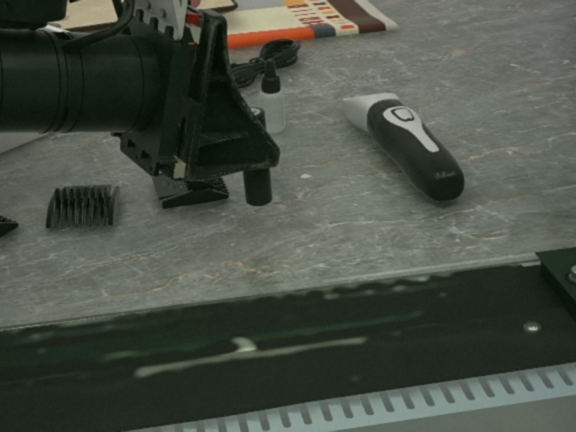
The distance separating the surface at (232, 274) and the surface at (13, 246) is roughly 15.4 centimeters.
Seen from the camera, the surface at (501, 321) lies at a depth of 63.1 centimeters.
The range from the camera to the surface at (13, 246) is 72.7 centimeters.
